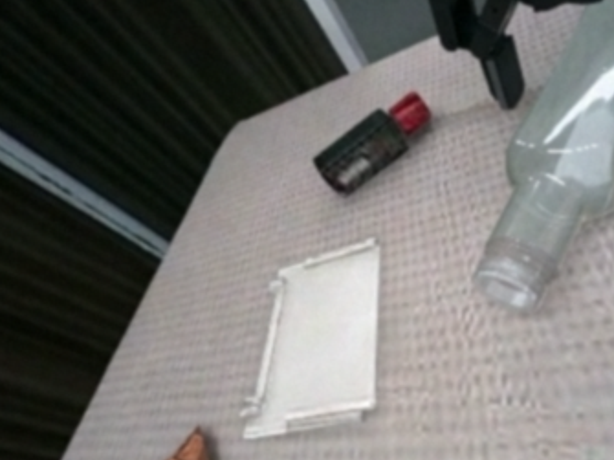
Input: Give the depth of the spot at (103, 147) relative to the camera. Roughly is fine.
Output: 69 cm
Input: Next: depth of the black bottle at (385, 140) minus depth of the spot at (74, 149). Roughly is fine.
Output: -33 cm
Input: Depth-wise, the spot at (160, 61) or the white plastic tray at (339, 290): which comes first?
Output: The white plastic tray at (339, 290)
